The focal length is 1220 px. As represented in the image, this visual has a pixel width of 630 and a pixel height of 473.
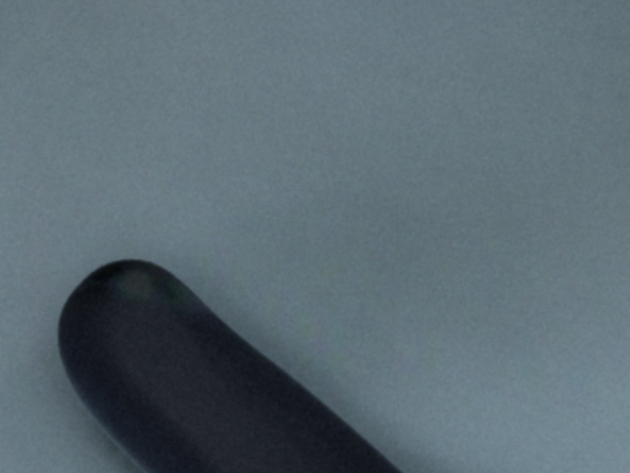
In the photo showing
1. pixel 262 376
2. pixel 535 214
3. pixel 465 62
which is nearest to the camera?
pixel 262 376

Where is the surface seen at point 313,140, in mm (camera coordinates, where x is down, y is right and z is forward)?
(-37, -1, 467)

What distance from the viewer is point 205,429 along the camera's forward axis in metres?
0.366

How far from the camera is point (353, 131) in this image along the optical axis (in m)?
0.468

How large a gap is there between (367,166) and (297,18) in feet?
0.262

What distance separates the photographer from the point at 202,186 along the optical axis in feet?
1.501

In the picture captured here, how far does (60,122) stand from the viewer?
0.477m

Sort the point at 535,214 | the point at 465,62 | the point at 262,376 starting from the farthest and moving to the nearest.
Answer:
1. the point at 465,62
2. the point at 535,214
3. the point at 262,376

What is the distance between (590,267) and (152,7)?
209mm

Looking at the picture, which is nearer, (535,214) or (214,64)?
(535,214)

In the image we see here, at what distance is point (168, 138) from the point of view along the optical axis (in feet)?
1.543

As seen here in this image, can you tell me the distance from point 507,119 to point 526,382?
0.368ft

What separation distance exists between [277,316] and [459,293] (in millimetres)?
64

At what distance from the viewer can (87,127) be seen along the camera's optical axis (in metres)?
0.475

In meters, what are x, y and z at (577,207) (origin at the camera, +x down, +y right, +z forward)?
(-0.011, 0.097, 0.445)

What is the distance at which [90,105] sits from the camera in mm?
481

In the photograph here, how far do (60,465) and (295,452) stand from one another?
86 millimetres

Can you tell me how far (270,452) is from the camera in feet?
1.186

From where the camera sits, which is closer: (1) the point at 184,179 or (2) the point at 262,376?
(2) the point at 262,376

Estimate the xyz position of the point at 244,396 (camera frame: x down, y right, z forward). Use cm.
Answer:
(4.8, -2.1, 37.2)

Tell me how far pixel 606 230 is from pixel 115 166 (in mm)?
183

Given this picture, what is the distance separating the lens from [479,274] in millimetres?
432

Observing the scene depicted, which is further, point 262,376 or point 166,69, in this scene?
point 166,69
